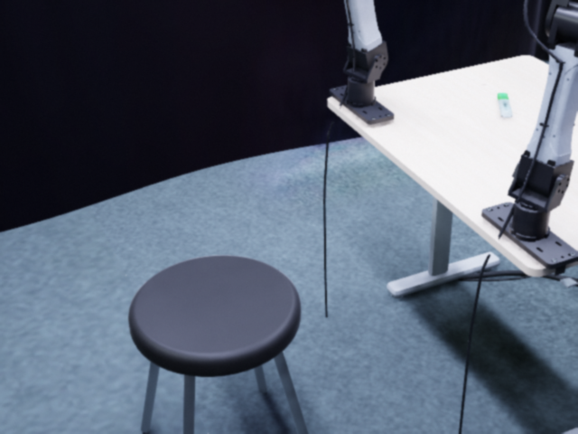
1. How far off is the spot at pixel <25, 78> from whoever took this picture? In cm, please. Leave out the unit.
257
2. How far off is the spot at pixel <121, 116> from whoever took this picture? In cm, please. Leave out the unit.
281
3. How far off is the stool at <167, 326> from whoever took this picture? In cm, please. Leave out the unit.
167
